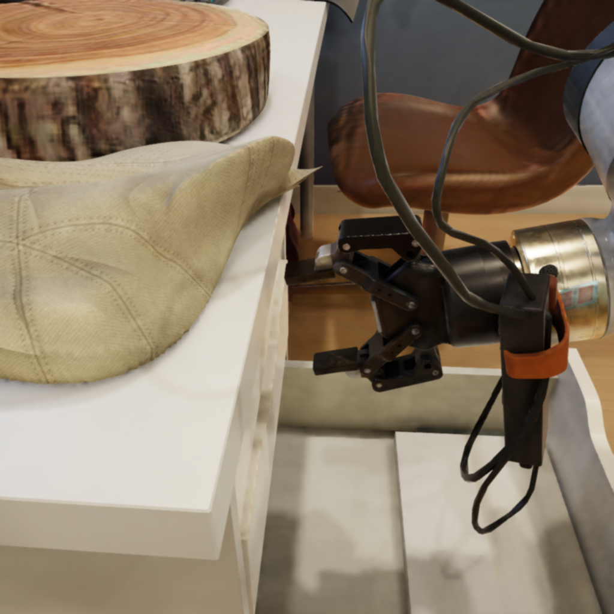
larger camera distance the beige cap at pixel (x=119, y=300) or the spot at pixel (x=291, y=205)	The spot at pixel (x=291, y=205)
nearest to cam (the spot at pixel (x=305, y=114)|the spot at pixel (x=345, y=122))	The spot at pixel (x=305, y=114)
distance the beige cap at pixel (x=119, y=300) to the spot at pixel (x=291, y=205)	154.5 cm
measured depth of the spot at pixel (x=67, y=105)	39.6 cm
depth to the spot at pixel (x=162, y=576)	36.9 cm
the spot at pixel (x=78, y=101) camera range	39.7 cm
the spot at pixel (x=409, y=54) depth from viewpoint	163.0 cm
